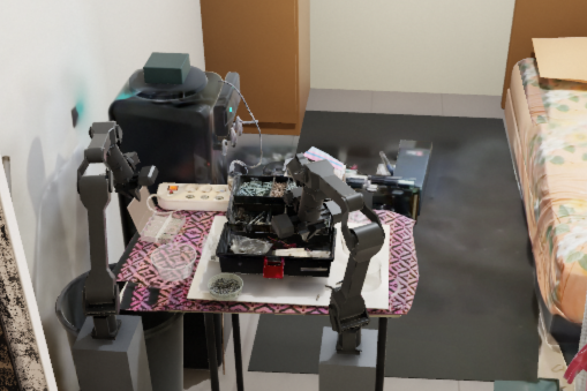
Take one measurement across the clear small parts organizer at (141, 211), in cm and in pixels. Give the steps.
True span ≈ 15.9 cm
Opposite edges: (130, 203), (175, 237)
Span in pixels = √((175 - 130)² + (237 - 203)²) = 56 px
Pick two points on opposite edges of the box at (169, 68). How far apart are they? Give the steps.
True span ≈ 15.2 cm
Opposite edges: (143, 68), (190, 68)
Span in pixels = 190 - 143 = 47 px
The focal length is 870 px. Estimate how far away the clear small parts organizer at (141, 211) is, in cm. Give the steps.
Depth = focal length × true span / span in pixels = 870 × 15.9 / 56 = 247.0 cm
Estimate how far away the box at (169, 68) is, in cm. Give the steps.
Depth = focal length × true span / span in pixels = 870 × 15.2 / 47 = 281.4 cm
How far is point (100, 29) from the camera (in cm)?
303.7
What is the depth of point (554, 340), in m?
3.30
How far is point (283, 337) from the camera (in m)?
3.34
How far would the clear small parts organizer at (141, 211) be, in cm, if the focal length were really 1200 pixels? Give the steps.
Depth = focal length × true span / span in pixels = 1200 × 15.9 / 56 = 340.7 cm
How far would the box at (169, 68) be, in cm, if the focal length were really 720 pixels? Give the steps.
Depth = focal length × true span / span in pixels = 720 × 15.2 / 47 = 232.9 cm
